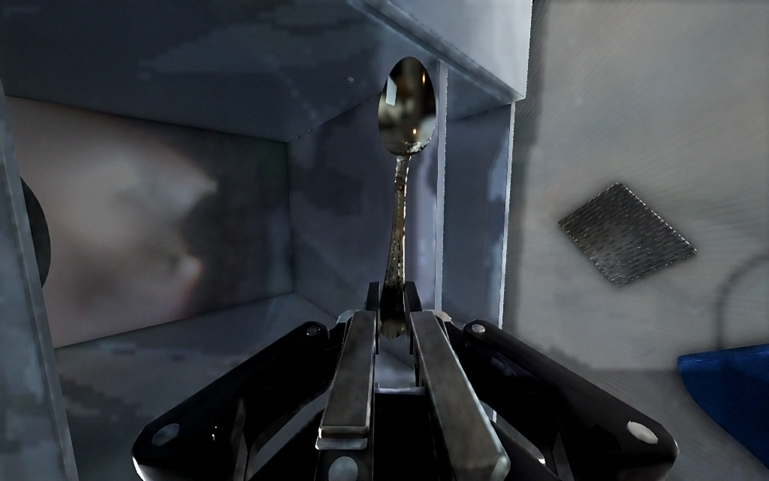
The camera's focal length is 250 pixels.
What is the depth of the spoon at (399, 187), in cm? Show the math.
True span ≈ 15.2 cm
Edge pixels: (386, 338), (412, 57)
Span in pixels = sqrt((412 - 386)^2 + (338 - 57)^2) = 282 px
Distance from the camera = focal length * true span / span in pixels = 250 * 15.2 / 282 = 13.5 cm
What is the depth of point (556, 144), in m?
0.28
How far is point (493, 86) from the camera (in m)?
0.21
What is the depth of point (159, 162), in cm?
28.9
